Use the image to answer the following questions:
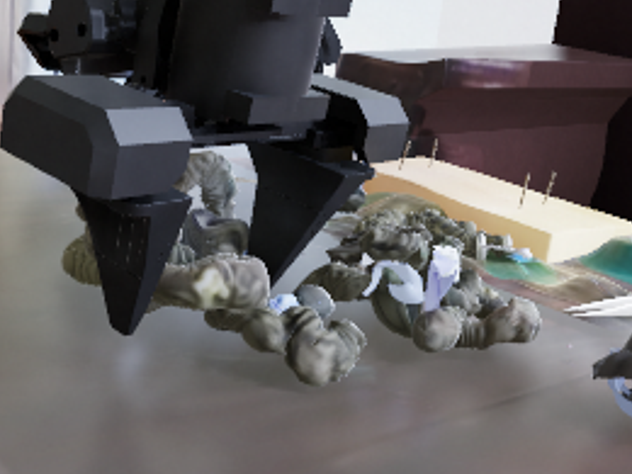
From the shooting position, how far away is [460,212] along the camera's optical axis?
59.7cm

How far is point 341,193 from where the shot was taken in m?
0.395

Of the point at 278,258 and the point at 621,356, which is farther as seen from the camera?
the point at 278,258

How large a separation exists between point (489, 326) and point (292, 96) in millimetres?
143

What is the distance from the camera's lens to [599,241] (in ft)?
1.878

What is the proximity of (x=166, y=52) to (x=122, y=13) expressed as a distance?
24mm

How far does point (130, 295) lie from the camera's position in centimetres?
33.5

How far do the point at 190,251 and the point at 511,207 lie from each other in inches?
10.00

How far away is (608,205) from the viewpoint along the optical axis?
1.594 metres

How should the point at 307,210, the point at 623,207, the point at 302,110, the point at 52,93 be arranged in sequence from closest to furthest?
1. the point at 52,93
2. the point at 302,110
3. the point at 307,210
4. the point at 623,207

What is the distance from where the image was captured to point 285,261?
0.406 m

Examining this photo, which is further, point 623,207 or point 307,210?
point 623,207

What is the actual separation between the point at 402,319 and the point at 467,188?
0.237 metres

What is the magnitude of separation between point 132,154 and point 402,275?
6.46 inches

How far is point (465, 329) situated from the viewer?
40.7 centimetres

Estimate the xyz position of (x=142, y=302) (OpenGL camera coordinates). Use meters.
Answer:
(-0.067, -0.025, -0.338)

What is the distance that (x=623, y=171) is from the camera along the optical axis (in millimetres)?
1569

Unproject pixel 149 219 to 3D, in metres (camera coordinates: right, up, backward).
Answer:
(-0.057, 0.006, -0.301)

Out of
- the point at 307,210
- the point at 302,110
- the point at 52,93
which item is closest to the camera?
the point at 52,93

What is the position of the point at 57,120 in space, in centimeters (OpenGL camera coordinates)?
(-8.4, 3.8, -28.0)

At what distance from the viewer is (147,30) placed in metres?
0.340

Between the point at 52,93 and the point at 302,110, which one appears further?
the point at 302,110

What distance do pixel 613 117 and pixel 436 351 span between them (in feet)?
4.203
